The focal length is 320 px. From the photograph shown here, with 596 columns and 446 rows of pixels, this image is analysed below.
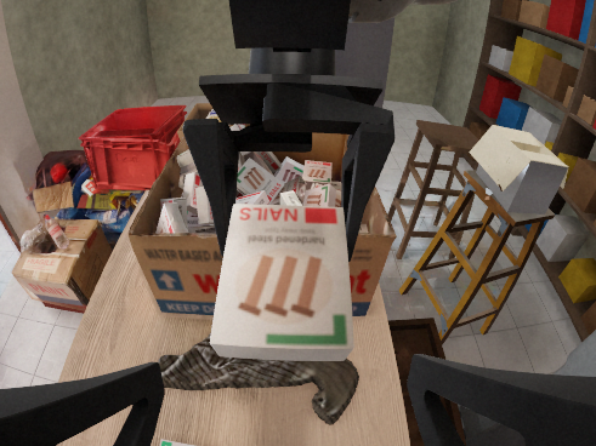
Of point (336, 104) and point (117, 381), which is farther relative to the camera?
point (336, 104)

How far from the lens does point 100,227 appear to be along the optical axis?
4.846 ft

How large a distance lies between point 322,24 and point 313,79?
61 mm

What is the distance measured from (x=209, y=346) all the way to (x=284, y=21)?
1.664 feet

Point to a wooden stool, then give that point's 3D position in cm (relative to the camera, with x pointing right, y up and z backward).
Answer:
(443, 138), at (70.5, 40.9, -139.1)

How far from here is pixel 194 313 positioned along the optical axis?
554mm

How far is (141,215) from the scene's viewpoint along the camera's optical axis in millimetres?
463

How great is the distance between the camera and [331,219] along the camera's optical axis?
18.6 centimetres

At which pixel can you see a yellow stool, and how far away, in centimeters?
[447, 321], 121.1 centimeters

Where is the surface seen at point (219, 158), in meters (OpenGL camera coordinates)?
(-0.041, 0.034, -0.160)

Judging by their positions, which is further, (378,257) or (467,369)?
(378,257)

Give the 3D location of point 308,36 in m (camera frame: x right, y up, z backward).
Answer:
(0.005, 0.070, -0.105)

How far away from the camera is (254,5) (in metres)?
0.092

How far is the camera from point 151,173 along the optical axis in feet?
4.367

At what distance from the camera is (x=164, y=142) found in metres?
1.304

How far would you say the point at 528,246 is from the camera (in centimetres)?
102.8

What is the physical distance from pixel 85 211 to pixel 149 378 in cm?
172.0

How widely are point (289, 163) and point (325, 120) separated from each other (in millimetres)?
611

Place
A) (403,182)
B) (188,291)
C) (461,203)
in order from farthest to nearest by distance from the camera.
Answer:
(403,182) → (461,203) → (188,291)
